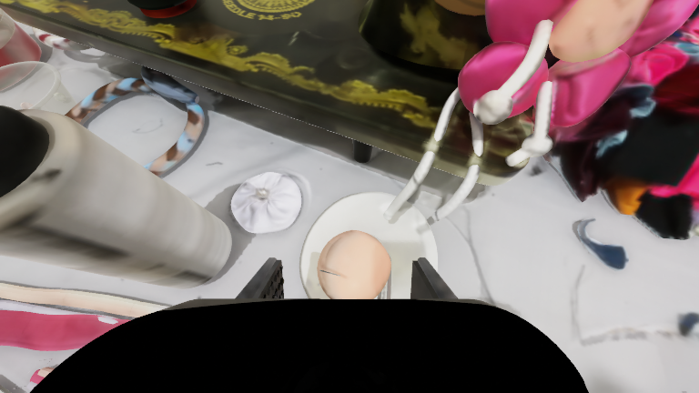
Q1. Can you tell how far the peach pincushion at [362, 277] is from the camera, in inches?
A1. 5

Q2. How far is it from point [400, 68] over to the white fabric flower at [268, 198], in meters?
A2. 0.12

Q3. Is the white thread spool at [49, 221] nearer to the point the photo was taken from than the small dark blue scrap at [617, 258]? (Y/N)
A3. Y

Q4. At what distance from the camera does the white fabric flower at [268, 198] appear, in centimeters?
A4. 18

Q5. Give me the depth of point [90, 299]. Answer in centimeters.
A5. 15

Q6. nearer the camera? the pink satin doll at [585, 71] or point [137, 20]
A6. pink satin doll at [585, 71]

